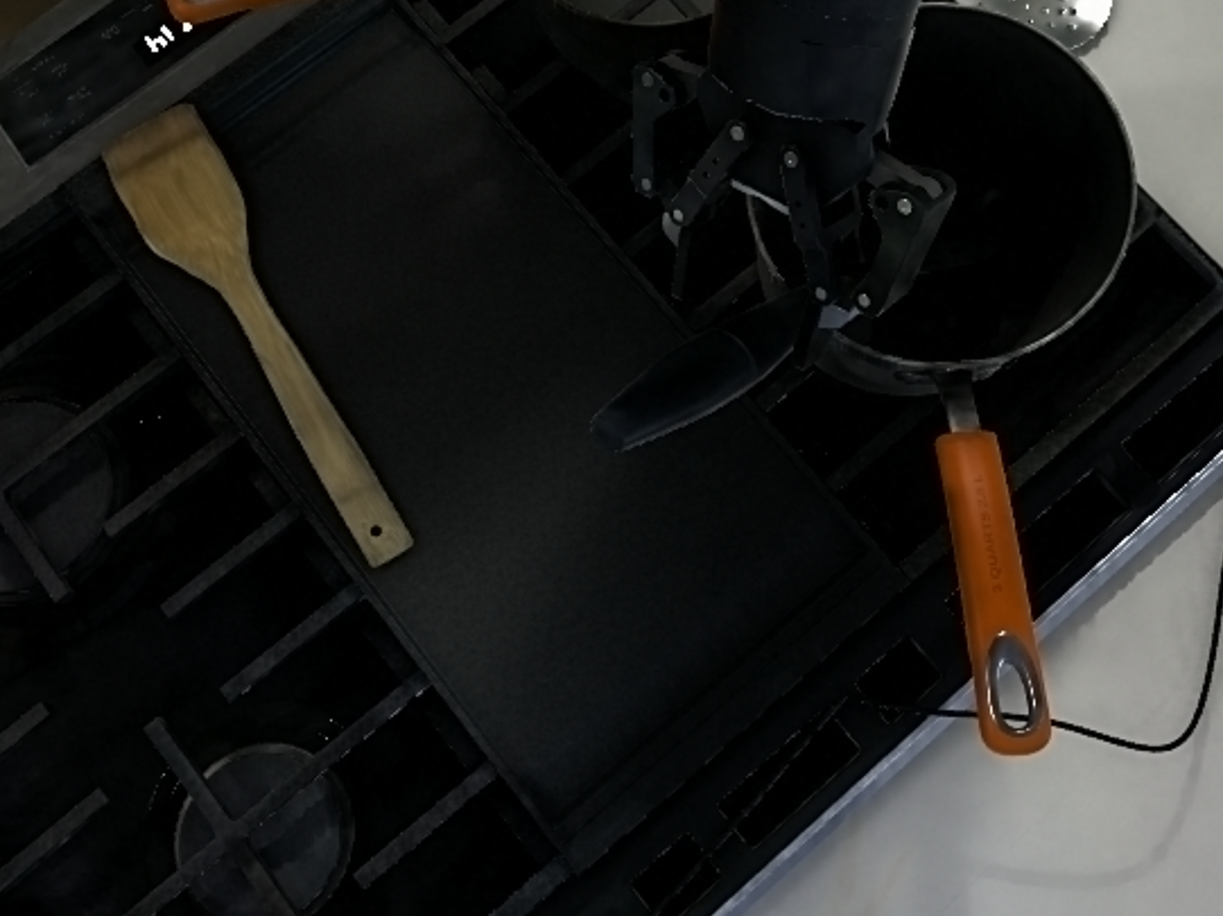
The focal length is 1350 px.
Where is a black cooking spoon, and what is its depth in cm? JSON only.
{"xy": [708, 363], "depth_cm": 55.1}
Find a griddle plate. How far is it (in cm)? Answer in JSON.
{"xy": [362, 184], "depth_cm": 80.0}
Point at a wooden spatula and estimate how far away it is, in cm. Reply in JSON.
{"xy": [184, 182], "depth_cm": 79.1}
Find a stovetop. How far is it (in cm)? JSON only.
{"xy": [23, 347], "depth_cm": 76.7}
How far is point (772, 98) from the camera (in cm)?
48.8
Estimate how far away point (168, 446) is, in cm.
80.3
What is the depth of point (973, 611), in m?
0.57
